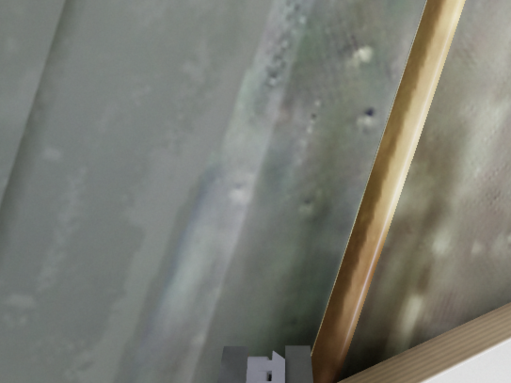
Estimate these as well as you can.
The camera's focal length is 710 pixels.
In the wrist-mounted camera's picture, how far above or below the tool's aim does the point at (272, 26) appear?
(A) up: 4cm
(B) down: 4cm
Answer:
(A) up: 4cm
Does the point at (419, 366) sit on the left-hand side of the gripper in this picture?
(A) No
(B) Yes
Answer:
(A) No
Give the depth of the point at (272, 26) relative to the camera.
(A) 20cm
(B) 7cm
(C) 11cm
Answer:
(C) 11cm
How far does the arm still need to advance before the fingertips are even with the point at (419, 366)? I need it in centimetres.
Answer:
2cm
